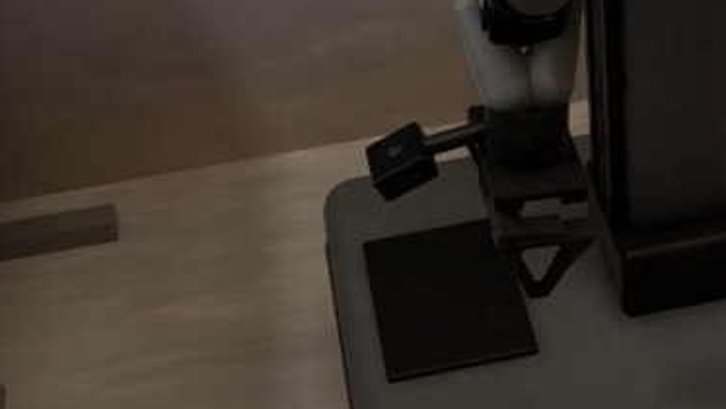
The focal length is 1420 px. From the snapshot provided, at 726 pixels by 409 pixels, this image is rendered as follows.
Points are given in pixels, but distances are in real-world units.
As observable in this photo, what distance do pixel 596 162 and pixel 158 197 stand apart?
0.751 meters

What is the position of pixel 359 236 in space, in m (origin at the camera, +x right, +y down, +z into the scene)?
(-0.004, 0.035, 1.532)

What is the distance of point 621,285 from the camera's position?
4.476 feet

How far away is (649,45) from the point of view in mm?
1205

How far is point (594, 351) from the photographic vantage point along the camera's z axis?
4.468 ft

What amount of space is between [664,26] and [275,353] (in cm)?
70.0

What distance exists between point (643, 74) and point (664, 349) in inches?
11.24

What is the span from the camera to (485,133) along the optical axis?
951 millimetres

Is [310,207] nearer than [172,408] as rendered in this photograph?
No

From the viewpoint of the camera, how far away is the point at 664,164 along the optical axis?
4.253 feet

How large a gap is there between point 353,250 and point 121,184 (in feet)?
1.842

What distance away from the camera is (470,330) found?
139.7cm

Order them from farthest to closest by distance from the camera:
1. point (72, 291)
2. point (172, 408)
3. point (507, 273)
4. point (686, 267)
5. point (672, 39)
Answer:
point (72, 291), point (172, 408), point (507, 273), point (686, 267), point (672, 39)

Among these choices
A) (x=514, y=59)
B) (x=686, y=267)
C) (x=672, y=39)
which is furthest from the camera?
(x=686, y=267)

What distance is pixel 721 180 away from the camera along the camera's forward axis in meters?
1.318

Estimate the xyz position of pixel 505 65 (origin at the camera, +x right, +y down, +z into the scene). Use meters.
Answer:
(0.092, -0.090, 0.916)

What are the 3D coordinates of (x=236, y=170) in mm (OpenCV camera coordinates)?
(-173, -47, 1961)

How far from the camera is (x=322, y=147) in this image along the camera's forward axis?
1973 millimetres

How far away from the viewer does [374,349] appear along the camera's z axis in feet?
4.620

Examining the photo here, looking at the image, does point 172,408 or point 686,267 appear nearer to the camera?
point 686,267

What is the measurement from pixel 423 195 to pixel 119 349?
0.441m

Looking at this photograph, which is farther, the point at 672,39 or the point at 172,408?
the point at 172,408

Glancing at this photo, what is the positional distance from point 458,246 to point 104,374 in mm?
491
